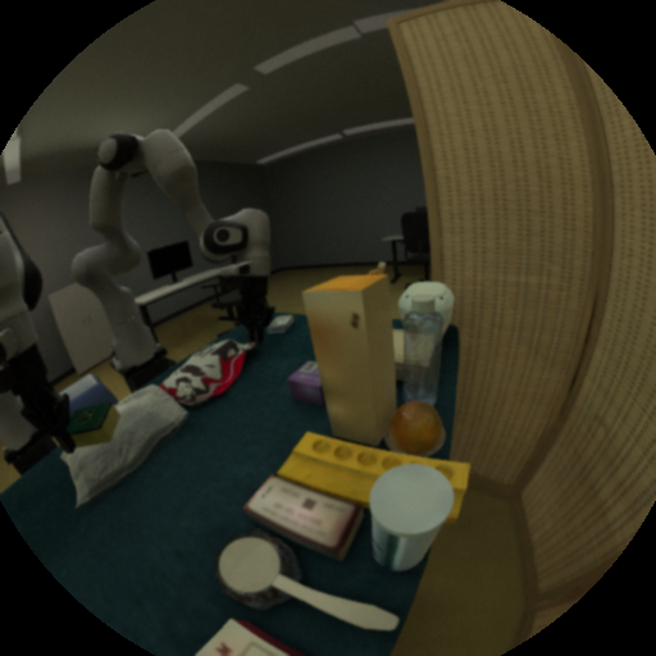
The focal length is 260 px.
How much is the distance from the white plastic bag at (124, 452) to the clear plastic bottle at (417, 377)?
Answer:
49 cm
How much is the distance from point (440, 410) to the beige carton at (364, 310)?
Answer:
23 cm
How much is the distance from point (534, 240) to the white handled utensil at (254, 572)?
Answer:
76 cm
